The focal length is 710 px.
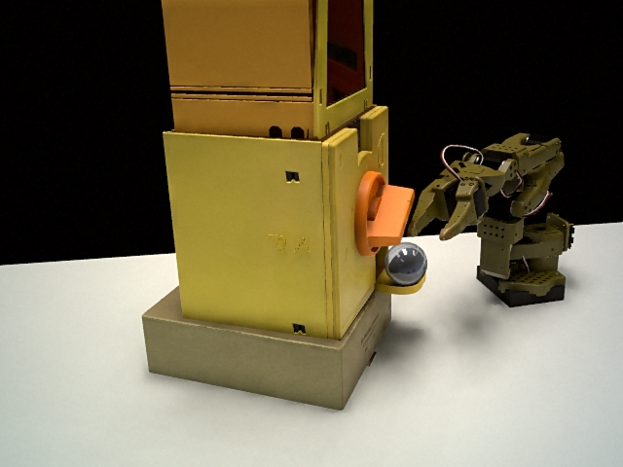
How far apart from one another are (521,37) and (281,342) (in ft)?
5.186

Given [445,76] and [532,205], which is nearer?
[532,205]

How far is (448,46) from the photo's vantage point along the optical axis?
6.563 ft

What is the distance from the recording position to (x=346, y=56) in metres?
0.716

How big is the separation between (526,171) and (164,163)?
4.426ft

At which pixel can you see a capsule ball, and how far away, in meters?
[400,264], 0.800 meters

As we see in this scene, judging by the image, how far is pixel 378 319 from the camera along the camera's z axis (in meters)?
0.838

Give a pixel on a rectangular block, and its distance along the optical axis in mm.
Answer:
(198, 355), 770 mm

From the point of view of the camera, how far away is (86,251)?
2099mm

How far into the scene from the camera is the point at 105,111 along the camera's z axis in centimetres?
196.8

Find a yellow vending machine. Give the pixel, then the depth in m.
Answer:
(309, 238), 0.685 m

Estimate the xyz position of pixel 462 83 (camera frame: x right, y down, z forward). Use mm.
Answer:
(434, -431, 2040)

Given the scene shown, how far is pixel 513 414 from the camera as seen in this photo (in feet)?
2.316

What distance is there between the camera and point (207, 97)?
0.680 meters

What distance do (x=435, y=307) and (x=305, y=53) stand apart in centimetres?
43.3

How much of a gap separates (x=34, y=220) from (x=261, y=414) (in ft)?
5.059

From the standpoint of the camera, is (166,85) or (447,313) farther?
(166,85)

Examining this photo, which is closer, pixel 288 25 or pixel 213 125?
pixel 288 25

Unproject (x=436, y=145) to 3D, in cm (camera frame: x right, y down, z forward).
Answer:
(36.8, -25.9, 209.5)

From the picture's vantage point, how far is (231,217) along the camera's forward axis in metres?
0.707
